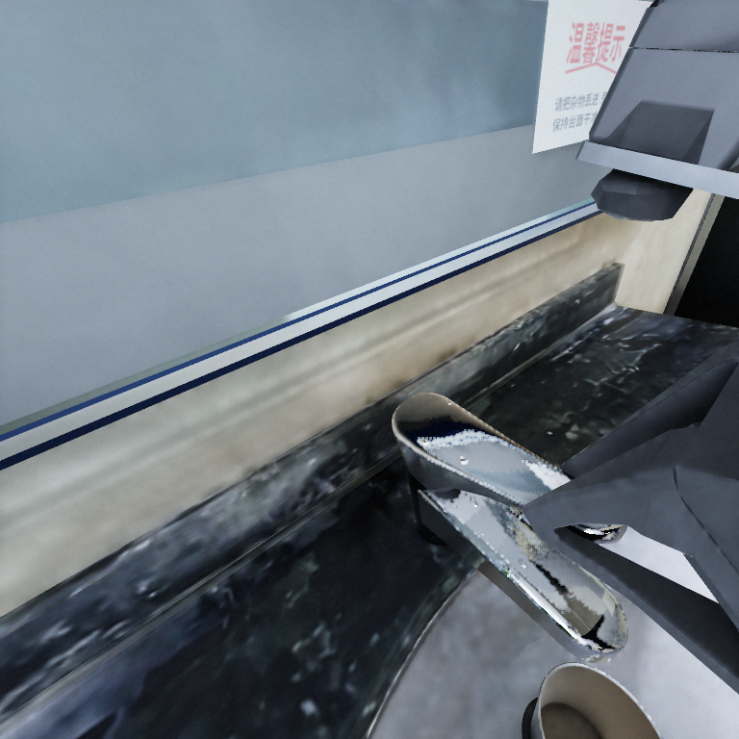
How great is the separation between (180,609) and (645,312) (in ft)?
2.234

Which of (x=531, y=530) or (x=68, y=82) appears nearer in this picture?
(x=68, y=82)

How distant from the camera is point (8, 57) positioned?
0.247 feet

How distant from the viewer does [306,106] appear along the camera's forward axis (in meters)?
0.114

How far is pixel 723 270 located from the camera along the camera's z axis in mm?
1237

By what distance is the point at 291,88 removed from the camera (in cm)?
10.9

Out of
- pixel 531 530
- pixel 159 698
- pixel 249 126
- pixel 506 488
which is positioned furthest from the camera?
pixel 159 698

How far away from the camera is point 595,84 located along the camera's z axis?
19.7 centimetres

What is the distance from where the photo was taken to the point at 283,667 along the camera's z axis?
0.190 metres

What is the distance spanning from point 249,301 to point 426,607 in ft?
0.762

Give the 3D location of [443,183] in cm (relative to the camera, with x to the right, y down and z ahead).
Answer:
(4.1, -10.3, 16.2)

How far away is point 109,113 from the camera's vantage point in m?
0.088

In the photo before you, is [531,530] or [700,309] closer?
[531,530]

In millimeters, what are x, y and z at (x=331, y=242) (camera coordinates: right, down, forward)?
(-18, -61, 141)

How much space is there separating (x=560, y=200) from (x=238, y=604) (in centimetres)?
39.9

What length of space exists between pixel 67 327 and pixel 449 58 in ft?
0.647

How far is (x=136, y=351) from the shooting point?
115 mm
